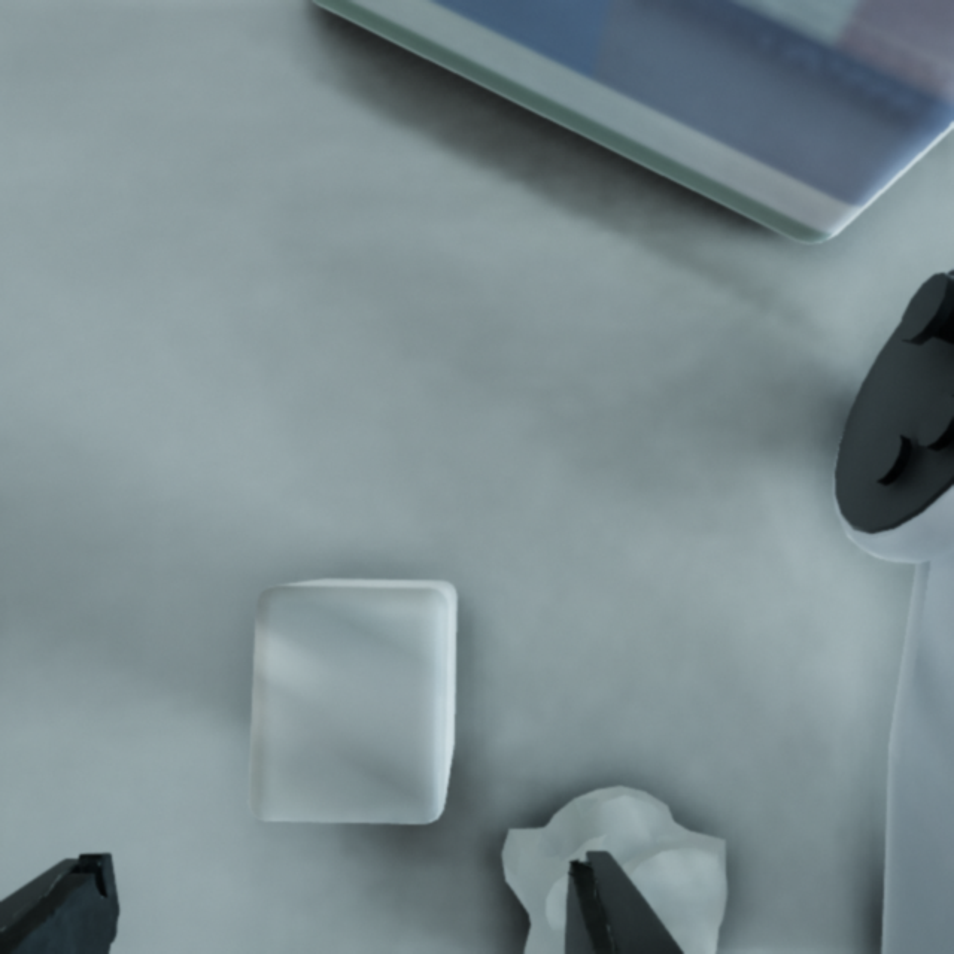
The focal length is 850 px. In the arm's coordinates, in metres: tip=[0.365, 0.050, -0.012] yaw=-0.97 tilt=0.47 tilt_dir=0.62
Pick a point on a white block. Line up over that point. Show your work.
White block: pixel (394, 711)
Where the gripper would land: (400, 753)
Offset right in the image ≈ 0.004 m
Offset up in the image ≈ 0.017 m
Image right, in the arm's axes = (cos(yaw), sin(yaw)) = (cos(-0.97), sin(-0.97)) = (0.565, -0.825)
Image up, in the arm's axes = (-sin(yaw), cos(yaw)) = (0.825, 0.565)
Move = offset right · image right + offset up · image up = 0.004 · (0.565, -0.825) + 0.017 · (0.825, 0.565) = (0.016, 0.006) m
Target = tip + move = (0.365, 0.050) + (0.016, 0.006) = (0.381, 0.056) m
Length of the move = √(0.016² + 0.006²) = 0.017 m
Lined up before the move (within 0.02 m)? 0.017 < 0.02, so yes
